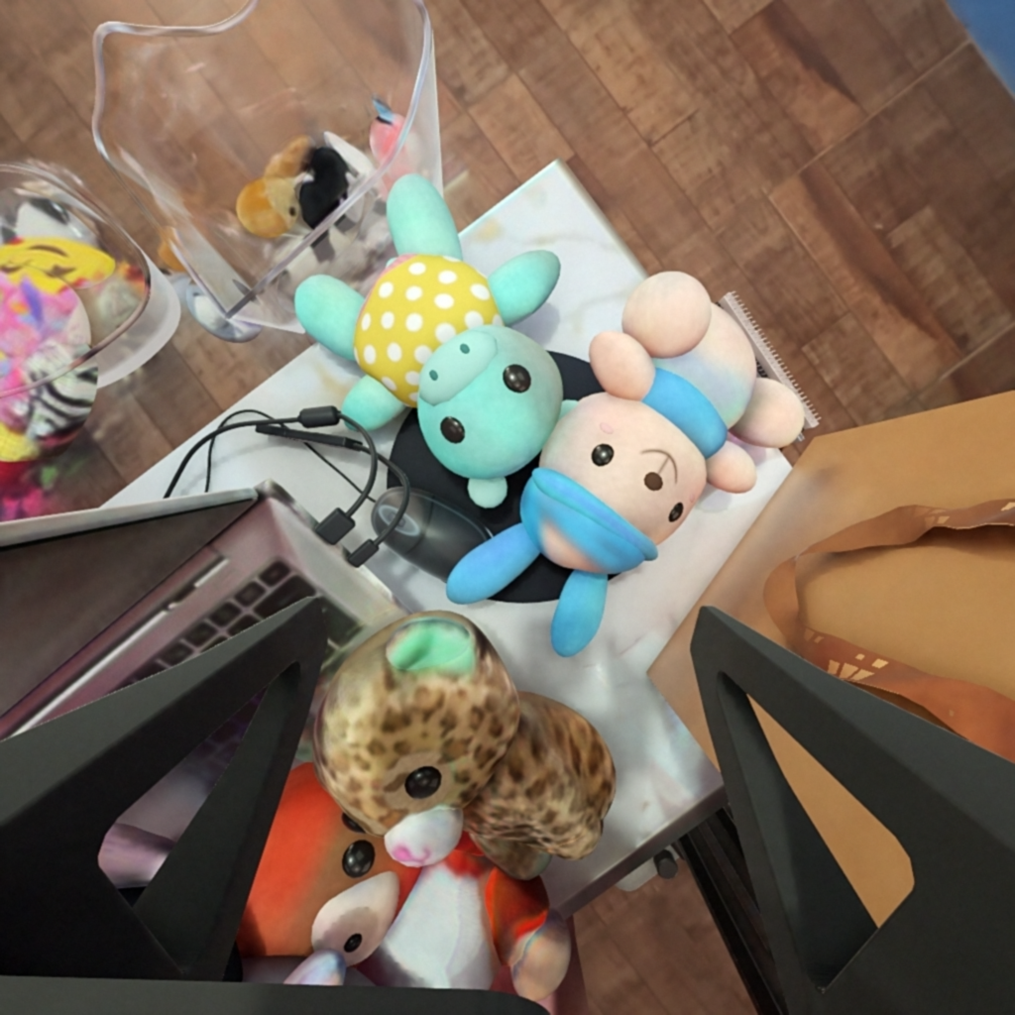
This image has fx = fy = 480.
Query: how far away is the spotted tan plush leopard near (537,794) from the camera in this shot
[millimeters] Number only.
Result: 260
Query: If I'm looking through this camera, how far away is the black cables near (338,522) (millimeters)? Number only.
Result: 253
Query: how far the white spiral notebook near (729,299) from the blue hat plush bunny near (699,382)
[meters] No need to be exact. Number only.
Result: 0.69
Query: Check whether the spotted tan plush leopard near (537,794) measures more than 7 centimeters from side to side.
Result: Yes
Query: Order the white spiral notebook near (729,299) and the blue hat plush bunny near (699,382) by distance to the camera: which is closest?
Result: blue hat plush bunny
